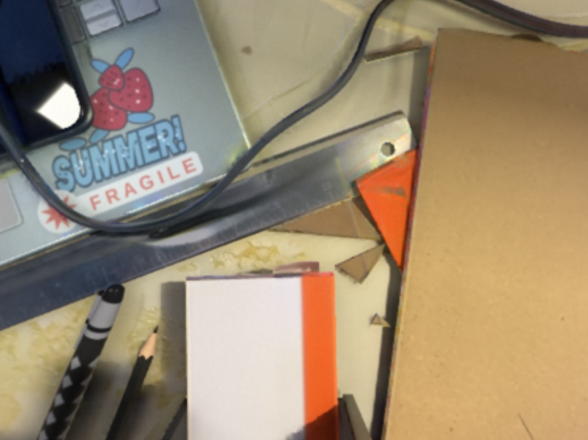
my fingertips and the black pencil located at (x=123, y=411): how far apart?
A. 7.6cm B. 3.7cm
A. 7.6cm
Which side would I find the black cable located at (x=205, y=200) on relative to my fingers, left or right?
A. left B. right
A. left
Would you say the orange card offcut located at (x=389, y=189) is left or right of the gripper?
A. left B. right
B. right
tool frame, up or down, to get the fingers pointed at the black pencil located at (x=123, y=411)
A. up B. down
B. down
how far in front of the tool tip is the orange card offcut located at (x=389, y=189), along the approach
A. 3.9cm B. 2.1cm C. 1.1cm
B. 2.1cm
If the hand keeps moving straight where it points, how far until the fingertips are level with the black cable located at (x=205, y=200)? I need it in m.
0.010m
